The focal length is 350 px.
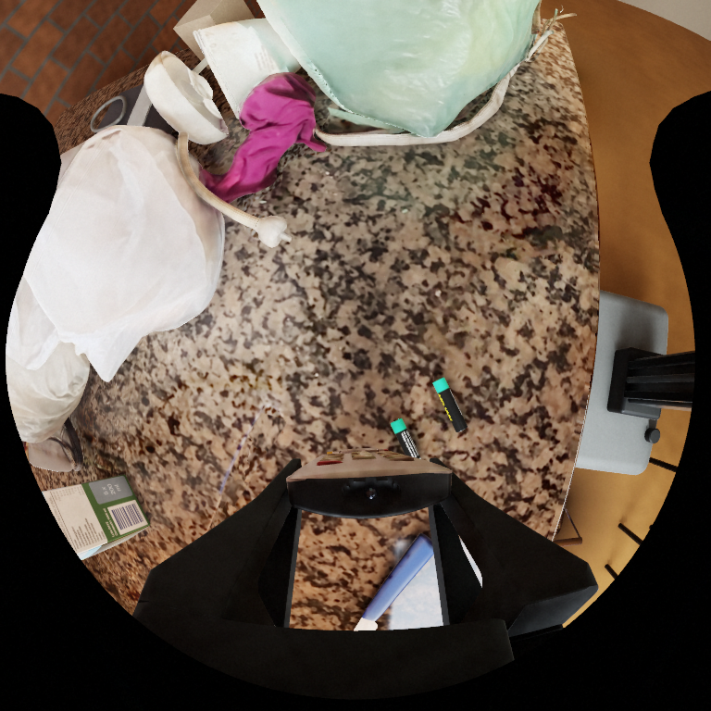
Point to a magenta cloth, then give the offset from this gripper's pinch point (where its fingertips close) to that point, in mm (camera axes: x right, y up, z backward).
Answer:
[285,123], offset (-71, 267, -156)

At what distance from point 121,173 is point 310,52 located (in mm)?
170

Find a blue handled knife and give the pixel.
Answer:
(403, 573)

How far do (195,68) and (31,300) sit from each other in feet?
1.07

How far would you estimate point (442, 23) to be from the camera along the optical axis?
161 mm

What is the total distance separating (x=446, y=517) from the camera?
0.11 m

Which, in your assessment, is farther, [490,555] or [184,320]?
[184,320]

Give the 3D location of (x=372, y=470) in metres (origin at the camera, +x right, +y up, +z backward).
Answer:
(0.005, -0.032, -0.094)

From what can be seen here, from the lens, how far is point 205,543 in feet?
0.22

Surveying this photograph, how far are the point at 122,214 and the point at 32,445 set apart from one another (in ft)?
1.70

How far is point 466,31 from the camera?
0.547ft

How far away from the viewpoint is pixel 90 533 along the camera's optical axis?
9.90 inches

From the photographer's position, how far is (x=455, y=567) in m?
0.10

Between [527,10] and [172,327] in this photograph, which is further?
[172,327]

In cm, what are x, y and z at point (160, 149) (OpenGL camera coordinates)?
(-18.1, 19.2, -25.4)

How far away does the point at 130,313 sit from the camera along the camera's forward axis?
0.23 metres

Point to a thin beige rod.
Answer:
[268, 227]

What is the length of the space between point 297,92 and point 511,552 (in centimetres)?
38.6

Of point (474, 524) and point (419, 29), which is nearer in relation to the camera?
point (474, 524)

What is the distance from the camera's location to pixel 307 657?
43 mm
